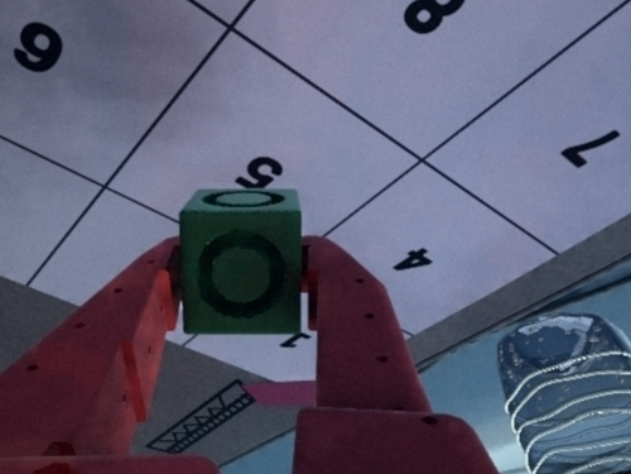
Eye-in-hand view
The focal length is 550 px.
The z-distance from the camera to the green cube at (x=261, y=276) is 3.9 in.
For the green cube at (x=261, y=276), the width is 0.8 in.
